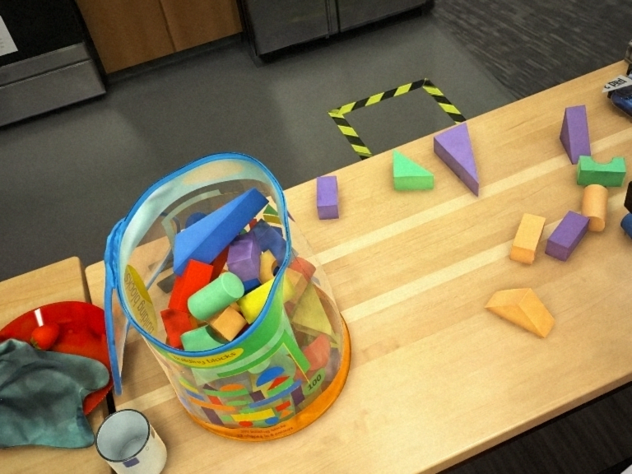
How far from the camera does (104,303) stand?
0.86 meters

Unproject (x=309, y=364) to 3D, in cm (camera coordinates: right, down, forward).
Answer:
(-0.8, 17.1, 89.8)

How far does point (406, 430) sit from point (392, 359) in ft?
0.39

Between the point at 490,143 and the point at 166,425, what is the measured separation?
79.4cm

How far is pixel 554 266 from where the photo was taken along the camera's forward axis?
1.11m

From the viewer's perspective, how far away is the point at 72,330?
1148mm

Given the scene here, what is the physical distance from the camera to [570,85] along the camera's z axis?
1397 millimetres

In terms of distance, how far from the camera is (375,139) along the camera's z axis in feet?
9.49

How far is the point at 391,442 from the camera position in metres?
0.95

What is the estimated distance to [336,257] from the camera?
1183 mm

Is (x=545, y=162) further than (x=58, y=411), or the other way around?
(x=545, y=162)

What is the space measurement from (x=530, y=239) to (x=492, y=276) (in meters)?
0.09

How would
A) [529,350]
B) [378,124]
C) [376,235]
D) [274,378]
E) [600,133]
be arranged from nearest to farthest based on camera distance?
[274,378], [529,350], [376,235], [600,133], [378,124]

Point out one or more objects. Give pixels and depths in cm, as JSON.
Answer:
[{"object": "orange cylinder", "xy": [597, 208], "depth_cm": 112.9}, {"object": "green arch block", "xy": [589, 175], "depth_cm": 119.6}, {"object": "orange triangle", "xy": [521, 301], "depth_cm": 101.4}, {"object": "purple triangle", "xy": [577, 118], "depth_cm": 124.4}, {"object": "blue block", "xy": [204, 234], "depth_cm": 94.8}, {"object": "toy strawberry", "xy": [44, 336], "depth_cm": 110.6}]

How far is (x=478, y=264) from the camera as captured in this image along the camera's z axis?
1.13 m

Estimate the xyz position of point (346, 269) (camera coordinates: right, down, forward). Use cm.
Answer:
(5.2, 5.6, 116.3)

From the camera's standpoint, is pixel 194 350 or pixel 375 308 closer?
pixel 194 350

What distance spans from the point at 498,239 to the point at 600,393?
30.4 cm
